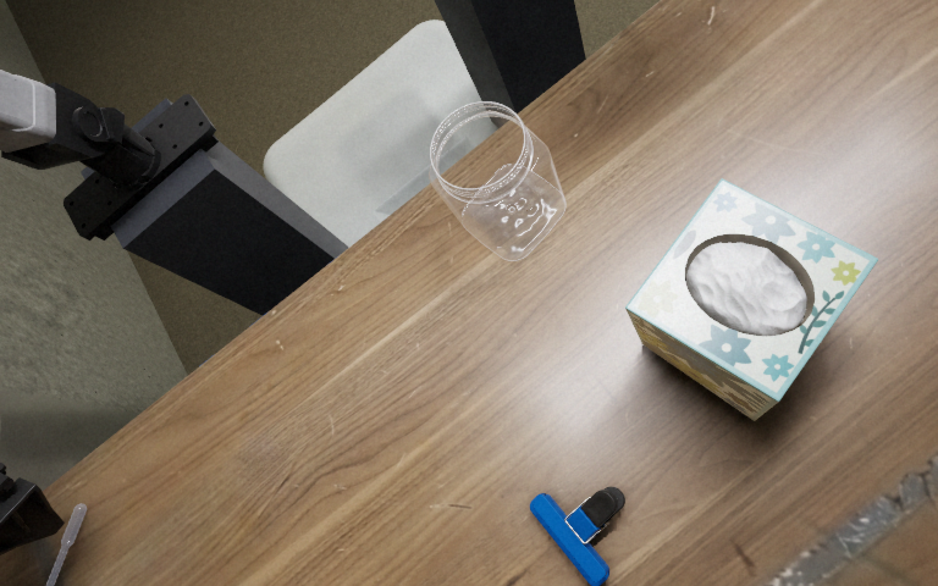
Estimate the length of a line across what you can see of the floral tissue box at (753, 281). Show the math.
Actual span ≈ 14.4 cm
Edge pixels: (687, 375), (798, 217)
Span in pixels = √((798 - 687)² + (375 - 217)²) = 193 px
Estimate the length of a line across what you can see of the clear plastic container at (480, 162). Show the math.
Actual span ≈ 9.4 cm
Edge pixels: (455, 216), (537, 137)
Span in pixels = √((537 - 455)² + (216 - 137)²) = 114 px
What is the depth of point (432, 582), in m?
0.561
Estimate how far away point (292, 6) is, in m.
2.017
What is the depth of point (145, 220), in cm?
77.6
